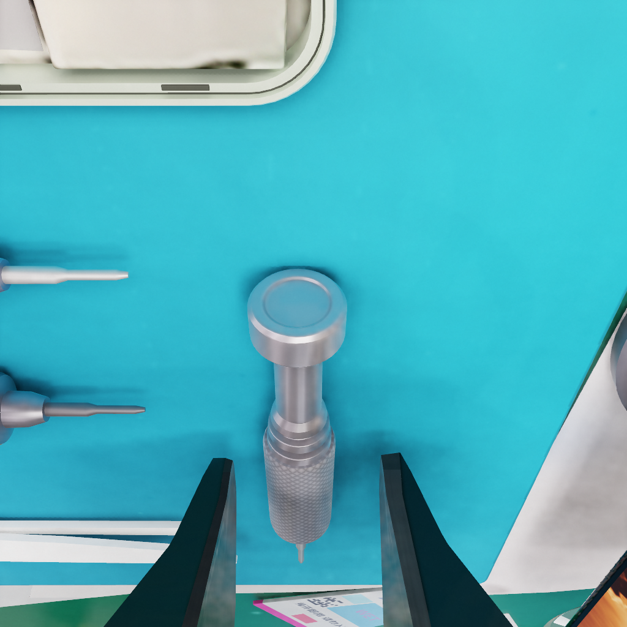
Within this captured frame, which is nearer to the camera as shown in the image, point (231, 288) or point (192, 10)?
point (192, 10)

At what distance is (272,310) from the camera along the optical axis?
0.115m

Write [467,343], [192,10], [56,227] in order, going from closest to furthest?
1. [192,10]
2. [56,227]
3. [467,343]

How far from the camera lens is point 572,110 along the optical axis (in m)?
0.099

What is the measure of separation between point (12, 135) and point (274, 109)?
4.0 centimetres

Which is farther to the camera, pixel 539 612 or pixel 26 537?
pixel 539 612

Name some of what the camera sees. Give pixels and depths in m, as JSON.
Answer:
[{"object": "purple-grey screwdriver", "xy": [49, 278], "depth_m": 0.112}, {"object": "grey screwdriver", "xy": [300, 479], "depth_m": 0.146}]

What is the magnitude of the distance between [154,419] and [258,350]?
53mm

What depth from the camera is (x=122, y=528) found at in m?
0.194

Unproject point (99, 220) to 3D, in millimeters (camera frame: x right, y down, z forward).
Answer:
(-36, -16, 115)

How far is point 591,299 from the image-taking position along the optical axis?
0.420ft

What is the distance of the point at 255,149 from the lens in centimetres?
10.4

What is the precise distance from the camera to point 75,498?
0.617 feet

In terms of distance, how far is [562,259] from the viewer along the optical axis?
0.396ft

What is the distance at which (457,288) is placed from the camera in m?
0.126

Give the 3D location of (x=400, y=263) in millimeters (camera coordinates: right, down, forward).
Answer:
(16, -9, 122)

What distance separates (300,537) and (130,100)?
11.7cm

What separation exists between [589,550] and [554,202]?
0.146m
